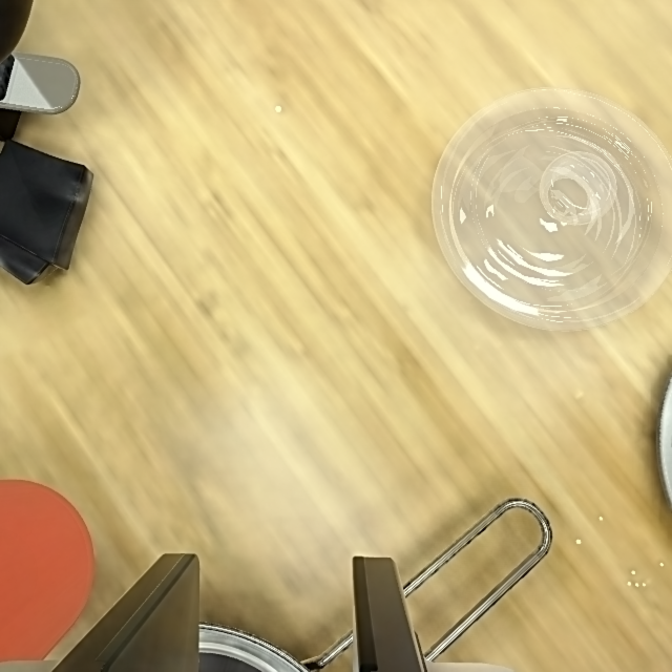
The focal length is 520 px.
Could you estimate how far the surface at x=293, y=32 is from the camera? I'd estimate 212 millimetres.
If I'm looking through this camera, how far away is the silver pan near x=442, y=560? Roughly 164 millimetres from the viewpoint.
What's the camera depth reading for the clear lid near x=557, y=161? It's about 174 millimetres away.
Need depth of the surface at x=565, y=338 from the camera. Depth: 196 millimetres.
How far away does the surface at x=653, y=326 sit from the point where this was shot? It's roughly 197 millimetres from the lens.
